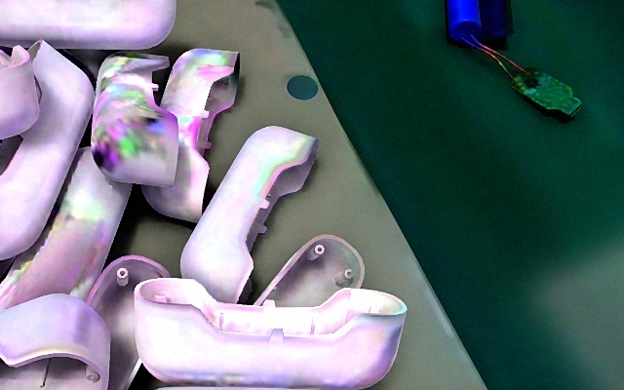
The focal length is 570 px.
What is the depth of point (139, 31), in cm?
24.9
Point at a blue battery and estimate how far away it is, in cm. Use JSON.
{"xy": [464, 19], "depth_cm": 33.4}
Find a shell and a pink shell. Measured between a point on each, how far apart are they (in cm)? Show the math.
Shell: at (128, 125), depth ~ 21.1 cm
Pink shell: at (236, 216), depth ~ 23.4 cm
Gap across the image ~ 5.1 cm
Depth gap = 23.4 - 21.1 = 2.3 cm
Straight-line distance = sqrt(gap across the image**2 + depth gap**2) = sqrt(5.1**2 + 2.3**2) = 5.6 cm
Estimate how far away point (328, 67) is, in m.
0.330
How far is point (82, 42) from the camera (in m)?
0.250
